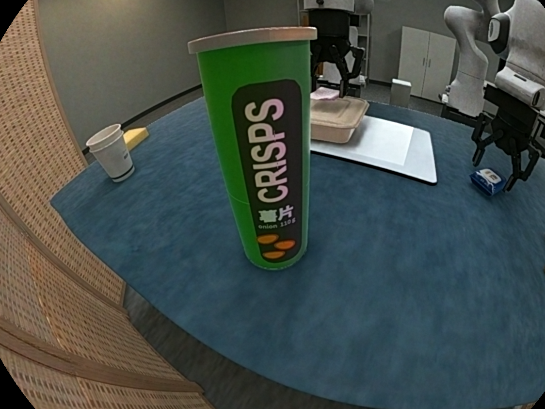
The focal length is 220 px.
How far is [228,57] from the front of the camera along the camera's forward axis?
92 millimetres

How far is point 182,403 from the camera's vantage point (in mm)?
409

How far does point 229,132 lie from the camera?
12.4 cm

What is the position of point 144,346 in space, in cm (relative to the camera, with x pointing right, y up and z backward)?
(-49.9, -54.8, -64.5)

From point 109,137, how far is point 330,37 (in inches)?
17.01

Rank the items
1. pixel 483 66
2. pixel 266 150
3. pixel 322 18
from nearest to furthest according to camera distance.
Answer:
pixel 266 150, pixel 322 18, pixel 483 66

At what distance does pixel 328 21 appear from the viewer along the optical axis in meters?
0.270

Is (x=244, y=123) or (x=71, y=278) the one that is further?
(x=71, y=278)

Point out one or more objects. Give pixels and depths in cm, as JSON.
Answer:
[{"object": "blue cookie pack", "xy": [488, 176], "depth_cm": 25.2}, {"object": "green chips can", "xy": [261, 158], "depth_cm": 13.2}, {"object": "beige lidded food box", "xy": [343, 138], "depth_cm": 37.3}, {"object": "white board", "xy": [386, 155], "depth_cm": 34.9}, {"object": "pink patterned rectangle", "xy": [330, 95], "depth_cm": 38.9}, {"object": "white paper cup", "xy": [104, 139], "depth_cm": 30.9}]

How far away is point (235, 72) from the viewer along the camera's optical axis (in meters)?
0.097

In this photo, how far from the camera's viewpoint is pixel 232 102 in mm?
110

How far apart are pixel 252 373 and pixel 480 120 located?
3.291 ft

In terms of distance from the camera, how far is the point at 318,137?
0.394 m

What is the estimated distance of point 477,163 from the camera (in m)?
0.294

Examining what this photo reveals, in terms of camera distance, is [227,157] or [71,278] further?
[71,278]

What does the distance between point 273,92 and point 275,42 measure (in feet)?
0.089

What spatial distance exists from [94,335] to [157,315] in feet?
1.705

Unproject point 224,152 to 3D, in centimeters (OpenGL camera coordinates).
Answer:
(-3.1, 3.3, -13.9)
